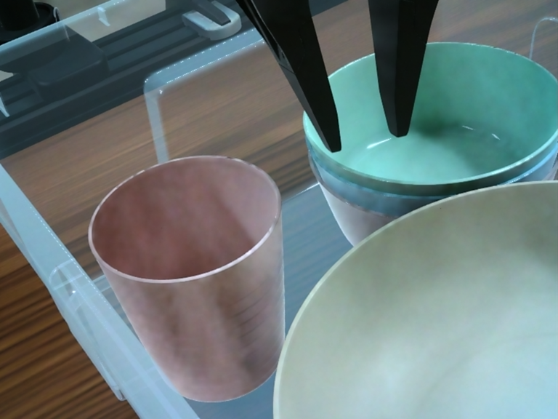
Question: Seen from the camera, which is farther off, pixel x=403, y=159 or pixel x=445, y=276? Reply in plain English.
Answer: The more distant is pixel x=403, y=159.

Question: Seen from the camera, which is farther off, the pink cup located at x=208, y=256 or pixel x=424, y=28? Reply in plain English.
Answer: The more distant is the pink cup located at x=208, y=256.

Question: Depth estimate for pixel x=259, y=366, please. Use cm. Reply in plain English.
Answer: Roughly 38.7 cm.

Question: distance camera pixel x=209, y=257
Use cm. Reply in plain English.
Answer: About 42.1 cm.

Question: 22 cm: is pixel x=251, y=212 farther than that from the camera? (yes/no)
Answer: Yes

